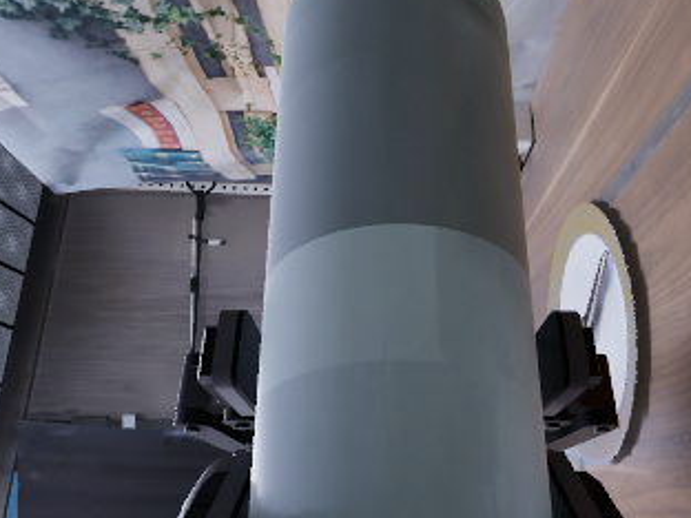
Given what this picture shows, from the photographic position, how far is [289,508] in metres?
0.12

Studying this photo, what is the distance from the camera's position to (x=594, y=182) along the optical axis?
58.9 cm

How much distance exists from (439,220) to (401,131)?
2.9cm

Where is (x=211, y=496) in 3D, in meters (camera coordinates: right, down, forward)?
(-0.031, 0.056, 0.142)

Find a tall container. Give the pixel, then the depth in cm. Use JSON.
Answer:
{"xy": [393, 291], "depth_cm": 13.2}

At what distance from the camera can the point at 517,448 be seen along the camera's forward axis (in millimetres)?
122

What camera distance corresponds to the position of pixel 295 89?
18.8cm

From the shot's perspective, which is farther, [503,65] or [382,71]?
[503,65]

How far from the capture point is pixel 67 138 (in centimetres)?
101.5

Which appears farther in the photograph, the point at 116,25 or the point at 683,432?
the point at 116,25

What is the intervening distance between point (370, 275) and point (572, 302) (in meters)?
0.58

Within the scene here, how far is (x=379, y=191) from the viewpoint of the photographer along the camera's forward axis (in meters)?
0.15

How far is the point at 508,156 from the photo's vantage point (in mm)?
172

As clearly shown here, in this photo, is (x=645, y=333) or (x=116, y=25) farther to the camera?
(x=116, y=25)

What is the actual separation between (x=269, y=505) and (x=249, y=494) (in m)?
0.02

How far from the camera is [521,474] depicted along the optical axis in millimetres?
119

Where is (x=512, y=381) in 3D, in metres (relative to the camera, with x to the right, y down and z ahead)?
(0.037, 0.027, 0.129)

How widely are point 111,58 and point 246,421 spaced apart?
0.74m
